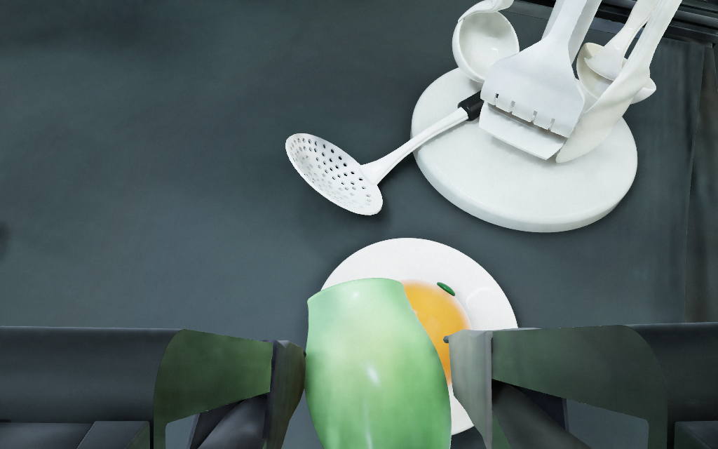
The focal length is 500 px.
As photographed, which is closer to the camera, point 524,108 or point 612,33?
point 524,108

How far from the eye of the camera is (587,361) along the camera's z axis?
61mm

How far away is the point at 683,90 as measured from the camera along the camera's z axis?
1.177 feet

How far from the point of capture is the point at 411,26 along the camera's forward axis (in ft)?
1.284

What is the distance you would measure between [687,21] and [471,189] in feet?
0.863

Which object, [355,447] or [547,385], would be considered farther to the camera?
[355,447]

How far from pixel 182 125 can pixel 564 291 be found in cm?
25.2

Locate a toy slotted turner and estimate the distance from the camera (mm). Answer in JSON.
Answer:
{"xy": [523, 76], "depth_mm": 233}

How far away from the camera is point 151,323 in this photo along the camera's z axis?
0.247m

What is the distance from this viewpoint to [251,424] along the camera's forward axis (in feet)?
0.319

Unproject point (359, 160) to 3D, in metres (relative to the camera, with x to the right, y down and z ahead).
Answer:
(0.000, -0.040, 0.311)

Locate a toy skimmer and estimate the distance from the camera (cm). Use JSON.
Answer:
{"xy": [382, 165], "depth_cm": 29.6}

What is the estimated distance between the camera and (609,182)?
0.290 metres

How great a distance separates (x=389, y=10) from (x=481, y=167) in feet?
0.601

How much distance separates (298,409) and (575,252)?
0.172 m

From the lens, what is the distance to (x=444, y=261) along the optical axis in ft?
0.859

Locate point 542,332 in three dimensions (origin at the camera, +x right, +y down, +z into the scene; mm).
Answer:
(27, 16, 74)

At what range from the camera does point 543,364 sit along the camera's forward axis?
0.243 feet
